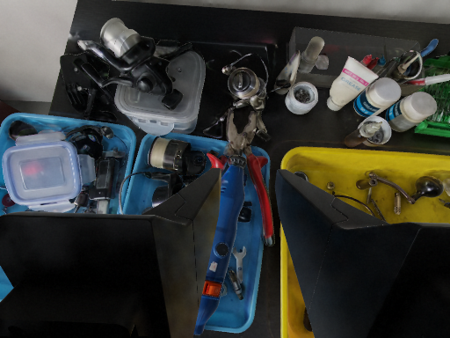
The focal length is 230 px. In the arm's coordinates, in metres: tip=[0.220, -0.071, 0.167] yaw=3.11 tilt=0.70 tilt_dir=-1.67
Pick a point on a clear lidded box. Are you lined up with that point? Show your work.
Clear lidded box: at (39, 167)
Going straight down, the gripper lands at: (227, 206)
Offset right in the image: about -0.256 m
Offset up in the image: about 0.045 m
Image right, in the arm's axes = (cos(yaw), sin(yaw)) = (cos(3.11), sin(3.11)) = (-1.000, 0.032)
Image up, in the arm's axes = (-sin(yaw), cos(yaw)) = (-0.032, -1.000)
Move = offset right * image right + offset up * image up = -0.256 * (-1.000, 0.032) + 0.045 * (-0.032, -1.000) = (0.255, -0.053) m
Goal = tip + move = (0.220, -0.071) + (0.255, -0.053) = (0.475, -0.124) m
Length of the move = sqrt(0.255^2 + (-0.053)^2) = 0.260 m
Lined up (within 0.02 m)? 0.260 >= 0.02, so no
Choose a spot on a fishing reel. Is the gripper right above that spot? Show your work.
Fishing reel: at (257, 93)
Going straight down, the gripper lands at: (227, 206)
Offset right in the image: about 0.037 m
Offset up in the image: about 0.162 m
Image right, in the arm's axes = (cos(yaw), sin(yaw)) = (cos(3.11), sin(3.11)) = (-1.000, 0.032)
Image up, in the arm's axes = (-sin(yaw), cos(yaw)) = (-0.032, -1.000)
Move = offset right * image right + offset up * image up = 0.037 * (-1.000, 0.032) + 0.162 * (-0.032, -1.000) = (-0.042, -0.161) m
Goal = tip + move = (0.220, -0.071) + (-0.042, -0.161) = (0.178, -0.232) m
Length of the move = sqrt((-0.042)^2 + (-0.161)^2) = 0.166 m
Lined up (within 0.02 m)? 0.166 >= 0.02, so no
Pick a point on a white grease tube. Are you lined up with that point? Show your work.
White grease tube: at (354, 85)
Going straight down, the gripper lands at: (227, 206)
Offset right in the image: about 0.188 m
Offset up in the image: about 0.190 m
Image right, in the arm's axes = (cos(yaw), sin(yaw)) = (cos(3.11), sin(3.11)) = (-1.000, 0.032)
Image up, in the arm's axes = (-sin(yaw), cos(yaw)) = (-0.032, -1.000)
Move = offset right * image right + offset up * image up = 0.188 * (-1.000, 0.032) + 0.190 * (-0.032, -1.000) = (-0.194, -0.184) m
Goal = tip + move = (0.220, -0.071) + (-0.194, -0.184) = (0.026, -0.255) m
Length of the move = sqrt((-0.194)^2 + (-0.184)^2) = 0.267 m
Lined up (within 0.02 m)? 0.267 >= 0.02, so no
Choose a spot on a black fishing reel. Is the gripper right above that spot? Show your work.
Black fishing reel: at (151, 73)
Going straight down, the gripper lands at: (227, 206)
Offset right in the image: about -0.101 m
Offset up in the image: about 0.157 m
Image right, in the arm's axes = (cos(yaw), sin(yaw)) = (cos(3.11), sin(3.11)) = (-1.000, 0.032)
Image up, in the arm's axes = (-sin(yaw), cos(yaw)) = (-0.032, -1.000)
Move = offset right * image right + offset up * image up = -0.101 * (-1.000, 0.032) + 0.157 * (-0.032, -1.000) = (0.096, -0.160) m
Goal = tip + move = (0.220, -0.071) + (0.096, -0.160) = (0.316, -0.231) m
Length of the move = sqrt(0.096^2 + (-0.160)^2) = 0.187 m
Lined up (within 0.02 m)? 0.187 >= 0.02, so no
